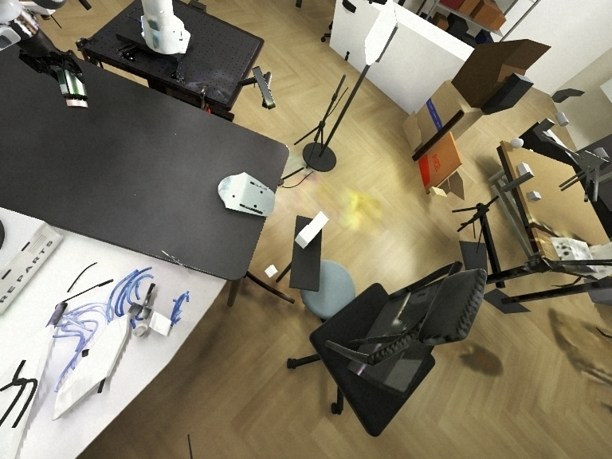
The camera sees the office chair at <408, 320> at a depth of 38.7 in.
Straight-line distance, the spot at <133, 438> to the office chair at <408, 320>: 52.9 in.
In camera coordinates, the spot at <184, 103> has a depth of 44.0 in.
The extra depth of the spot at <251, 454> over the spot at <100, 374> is 23.9 in.
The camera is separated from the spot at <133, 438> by 45.4 in.
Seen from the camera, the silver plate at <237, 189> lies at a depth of 39.3 in.
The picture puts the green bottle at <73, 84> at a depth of 32.3 in.
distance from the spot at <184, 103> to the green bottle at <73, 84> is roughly 14.9 in
